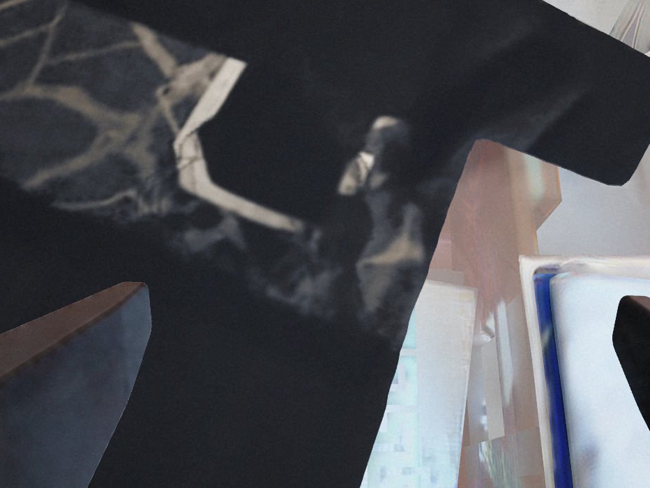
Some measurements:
Q: From the wrist camera view, is the point at column 291, row 225 on the gripper's left side? True or false?
A: True
Q: After a 700 mm push forward along its pointing axis, is the end effector still shy of the point at column 291, row 225? True or false?
A: False
Q: How far is the point at column 404, row 31 from the end of the gripper fingers?
A: Approx. 429 mm
